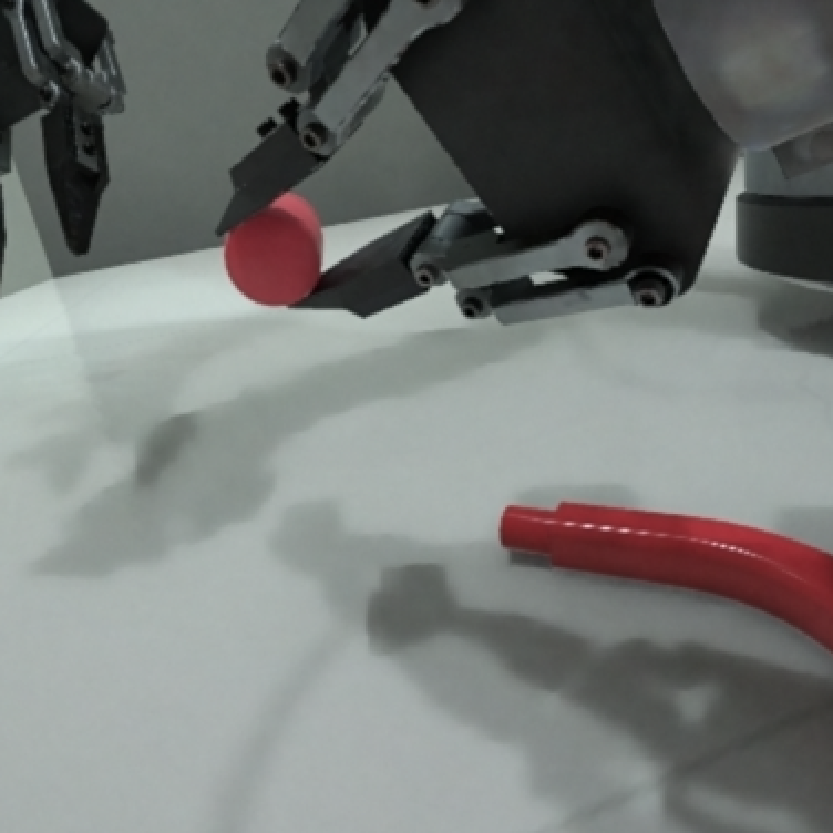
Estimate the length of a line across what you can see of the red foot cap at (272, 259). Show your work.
Actual size ≈ 3.1 cm
Opposite edges: (233, 285), (321, 228)
Size in the image = √((321 - 233)² + (285 - 228)²) = 105 px
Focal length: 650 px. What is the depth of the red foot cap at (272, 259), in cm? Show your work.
Depth = focal length × actual size / size in the image = 650 × 3.1 / 105 = 19.2 cm
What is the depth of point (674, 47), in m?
0.09
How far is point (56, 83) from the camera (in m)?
0.27
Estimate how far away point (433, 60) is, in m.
0.12
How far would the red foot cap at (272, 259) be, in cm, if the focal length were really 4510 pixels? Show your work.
Depth = focal length × actual size / size in the image = 4510 × 3.1 / 105 = 133.2 cm
